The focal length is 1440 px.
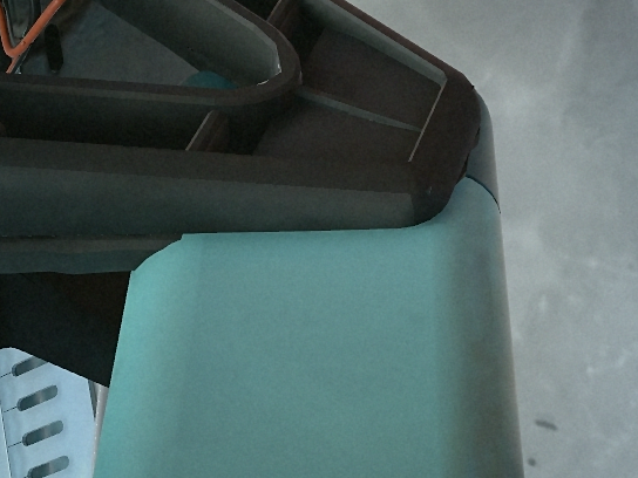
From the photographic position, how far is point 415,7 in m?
0.38

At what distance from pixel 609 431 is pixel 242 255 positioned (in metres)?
0.25

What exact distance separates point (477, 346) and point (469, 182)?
16mm

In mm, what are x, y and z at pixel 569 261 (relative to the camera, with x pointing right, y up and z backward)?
(59, -5, -340)

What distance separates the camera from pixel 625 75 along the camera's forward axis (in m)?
0.34

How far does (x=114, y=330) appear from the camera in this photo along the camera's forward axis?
14.7 centimetres

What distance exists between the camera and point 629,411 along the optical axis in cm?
32.7

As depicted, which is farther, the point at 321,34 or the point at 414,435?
the point at 321,34

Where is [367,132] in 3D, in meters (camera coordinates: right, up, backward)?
(0.003, 0.007, -0.100)

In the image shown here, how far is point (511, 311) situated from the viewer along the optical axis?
348 mm

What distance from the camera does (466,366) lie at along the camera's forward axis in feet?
0.29

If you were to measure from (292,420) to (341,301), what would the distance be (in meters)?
0.01

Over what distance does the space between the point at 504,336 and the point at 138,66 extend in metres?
0.33

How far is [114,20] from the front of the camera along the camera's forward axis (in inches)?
16.59

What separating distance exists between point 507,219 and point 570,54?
4.3 cm

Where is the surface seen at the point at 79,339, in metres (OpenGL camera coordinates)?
(-0.026, -0.011, -0.155)

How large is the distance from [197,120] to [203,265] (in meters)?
0.01

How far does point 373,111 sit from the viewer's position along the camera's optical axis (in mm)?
101

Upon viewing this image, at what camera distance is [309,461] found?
0.271 ft

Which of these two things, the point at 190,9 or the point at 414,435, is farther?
the point at 190,9
